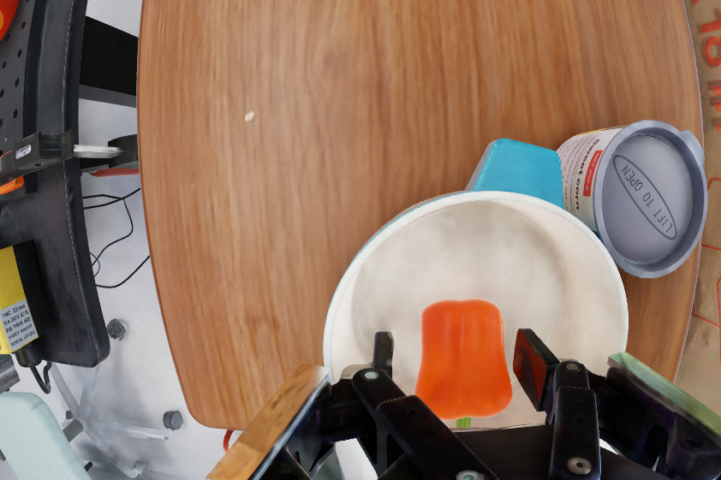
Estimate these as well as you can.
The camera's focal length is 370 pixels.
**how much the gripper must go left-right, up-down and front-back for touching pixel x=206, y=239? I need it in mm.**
130 millimeters to the left, 47 millimeters up and 29 millimeters forward

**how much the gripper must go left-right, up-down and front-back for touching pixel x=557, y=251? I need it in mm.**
55 millimeters to the right, 43 millimeters up and 17 millimeters forward

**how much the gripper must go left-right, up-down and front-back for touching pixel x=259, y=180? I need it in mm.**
97 millimeters to the left, 77 millimeters up and 29 millimeters forward

